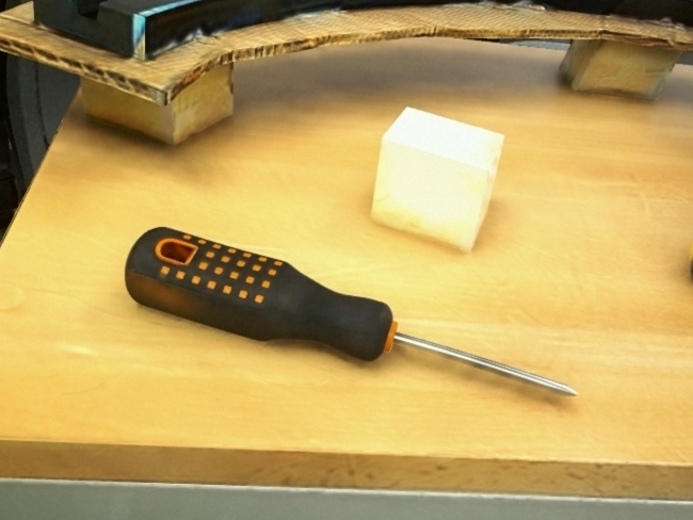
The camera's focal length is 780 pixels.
<question>How far does the white block @ (434, 196) lie from the point of view of this shot? Reply in plain English.</question>
<answer>In this image, the depth of the white block @ (434, 196) is roughly 367 mm.</answer>
<question>Depth check: which is nearer the camera, the black curved panel @ (214, 14) or pixel (94, 314)? Reply in plain English.</question>
<answer>Depth-wise, of the black curved panel @ (214, 14) and pixel (94, 314), the nearer is pixel (94, 314).</answer>
<question>How far off is pixel (329, 106) from whoever took this picture? Reply in plain English.</question>
<answer>The range from the camera to pixel (329, 106) is 498 mm.</answer>
<question>What distance is pixel (252, 455) from the camera at? Reply in plain English.</question>
<answer>The depth at pixel (252, 455) is 259 mm.</answer>
<question>If I'm looking through this camera, how far away is pixel (441, 197)? Reply in plain English.</question>
<answer>The depth at pixel (441, 197) is 366 mm.</answer>
